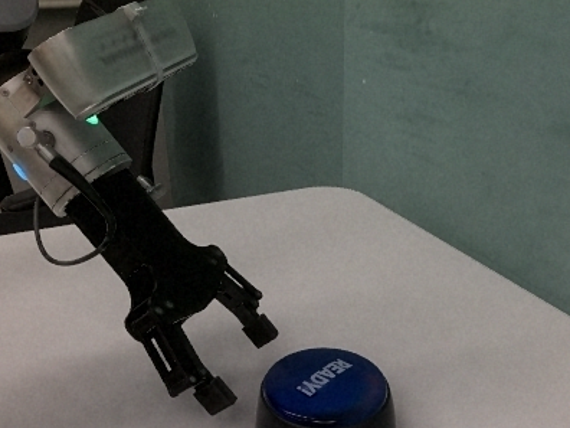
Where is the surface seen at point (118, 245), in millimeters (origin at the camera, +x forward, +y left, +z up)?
(355, 98, -19)

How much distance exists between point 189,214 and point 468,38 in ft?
1.24

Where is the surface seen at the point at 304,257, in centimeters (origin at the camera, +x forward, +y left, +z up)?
(61.6, -2.0, -4.4)

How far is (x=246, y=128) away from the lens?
1239 millimetres

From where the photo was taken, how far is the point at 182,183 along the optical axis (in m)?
2.00

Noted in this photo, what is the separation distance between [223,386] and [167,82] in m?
1.73

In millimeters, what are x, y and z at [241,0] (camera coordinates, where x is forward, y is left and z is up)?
(1153, 84, 405)

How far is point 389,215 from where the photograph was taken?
0.72 m

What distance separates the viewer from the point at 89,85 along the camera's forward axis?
28.7cm

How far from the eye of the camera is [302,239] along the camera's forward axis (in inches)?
25.90

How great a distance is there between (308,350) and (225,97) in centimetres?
103.0

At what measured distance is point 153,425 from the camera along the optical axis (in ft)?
1.25

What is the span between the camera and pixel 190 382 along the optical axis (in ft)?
1.08

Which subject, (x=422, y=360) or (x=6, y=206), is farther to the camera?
(x=6, y=206)

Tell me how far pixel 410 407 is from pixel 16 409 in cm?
26.2

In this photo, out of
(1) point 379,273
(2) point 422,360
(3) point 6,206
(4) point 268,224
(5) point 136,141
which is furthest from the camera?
(5) point 136,141

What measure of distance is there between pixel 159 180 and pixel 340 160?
1.45m

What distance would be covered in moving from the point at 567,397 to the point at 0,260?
0.54m

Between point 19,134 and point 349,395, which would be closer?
point 19,134

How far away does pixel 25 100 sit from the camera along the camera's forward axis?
337 millimetres

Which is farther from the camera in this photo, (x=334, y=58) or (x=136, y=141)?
(x=136, y=141)

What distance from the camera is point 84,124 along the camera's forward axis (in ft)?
1.16

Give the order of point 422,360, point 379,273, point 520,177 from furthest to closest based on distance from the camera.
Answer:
point 379,273 > point 520,177 > point 422,360
